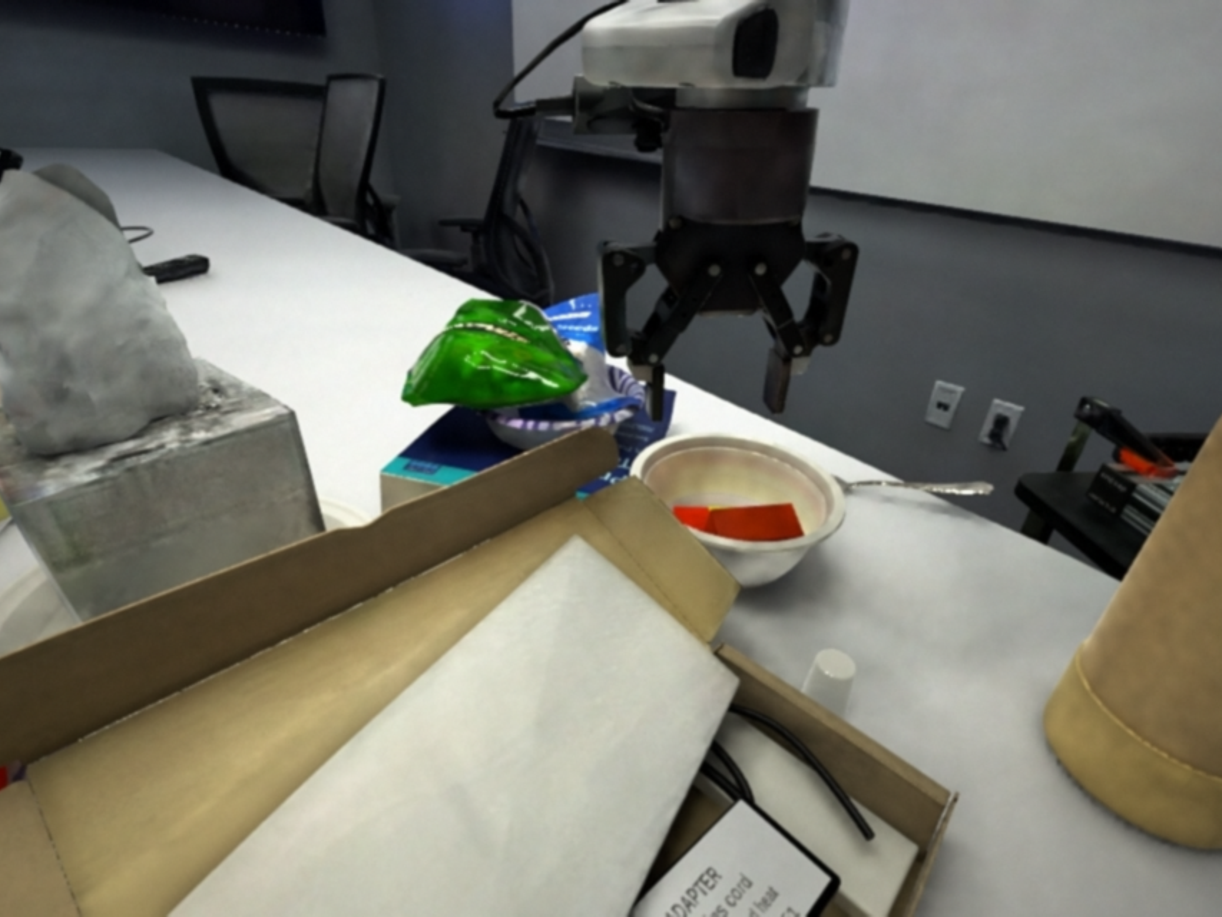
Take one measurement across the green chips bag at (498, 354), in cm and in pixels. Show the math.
Actual span ~ 12.6 cm
Opposite edges: (421, 351), (574, 357)
Apparent span = sqrt((574 - 421)**2 + (357 - 351)**2) = 153 px
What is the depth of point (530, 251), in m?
2.07
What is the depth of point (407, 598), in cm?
28.7
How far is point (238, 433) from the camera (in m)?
0.31
